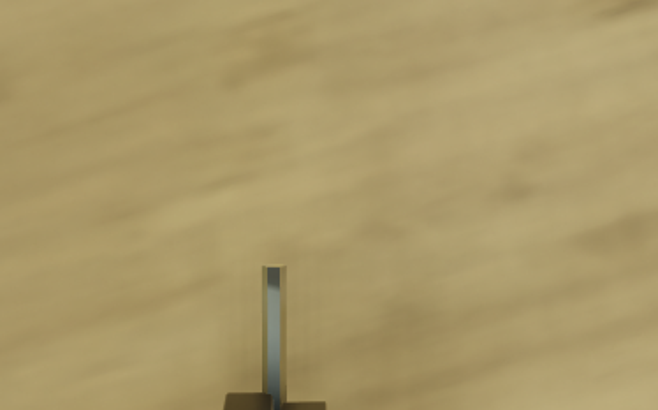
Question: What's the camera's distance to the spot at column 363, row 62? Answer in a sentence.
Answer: The camera sees the spot at column 363, row 62 at a depth of 8.4 inches.

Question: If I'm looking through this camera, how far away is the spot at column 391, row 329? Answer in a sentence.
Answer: The scene depth at the spot at column 391, row 329 is 8.6 inches.

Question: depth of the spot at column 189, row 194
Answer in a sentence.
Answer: The z-distance from the camera to the spot at column 189, row 194 is 8.5 inches.

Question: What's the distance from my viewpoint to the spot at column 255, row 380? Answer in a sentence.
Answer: The range from the camera to the spot at column 255, row 380 is 8.6 inches.

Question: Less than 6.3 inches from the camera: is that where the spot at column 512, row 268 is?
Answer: no

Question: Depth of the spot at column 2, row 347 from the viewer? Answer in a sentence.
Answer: The z-distance from the camera to the spot at column 2, row 347 is 8.6 inches.

